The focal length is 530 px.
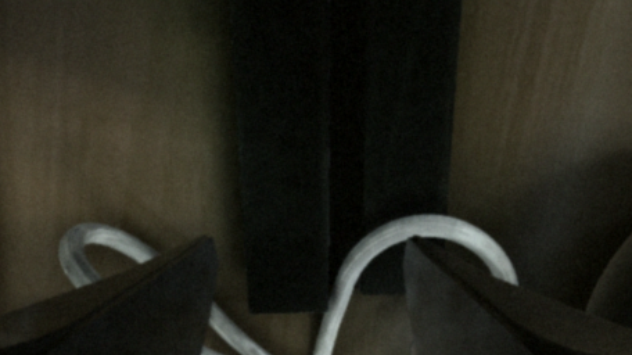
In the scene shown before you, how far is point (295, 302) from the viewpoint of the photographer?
6.61 inches

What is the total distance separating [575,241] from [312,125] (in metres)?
0.10

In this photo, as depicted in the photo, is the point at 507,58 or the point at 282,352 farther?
the point at 282,352

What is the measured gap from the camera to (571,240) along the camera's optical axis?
0.18m

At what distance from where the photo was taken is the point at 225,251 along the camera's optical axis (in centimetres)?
17.9

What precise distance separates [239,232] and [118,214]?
3.9 cm

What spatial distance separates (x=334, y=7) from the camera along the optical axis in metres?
0.15

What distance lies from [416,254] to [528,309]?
0.04 meters

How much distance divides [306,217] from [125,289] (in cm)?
8.4

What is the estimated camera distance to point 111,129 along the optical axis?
16.5 cm

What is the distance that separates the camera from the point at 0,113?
0.16 m

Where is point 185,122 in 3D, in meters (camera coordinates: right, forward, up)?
(-0.040, 0.164, 0.017)

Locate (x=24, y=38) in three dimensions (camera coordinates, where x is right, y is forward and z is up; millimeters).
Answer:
(-85, 155, 40)

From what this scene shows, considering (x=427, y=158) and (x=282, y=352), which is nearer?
(x=427, y=158)

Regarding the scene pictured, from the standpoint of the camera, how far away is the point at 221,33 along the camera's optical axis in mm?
156

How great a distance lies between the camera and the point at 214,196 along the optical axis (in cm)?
17.2

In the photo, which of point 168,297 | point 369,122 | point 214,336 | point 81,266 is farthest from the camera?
point 214,336

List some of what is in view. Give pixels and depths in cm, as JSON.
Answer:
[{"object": "thin white cord", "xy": [484, 247], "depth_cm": 14.4}]
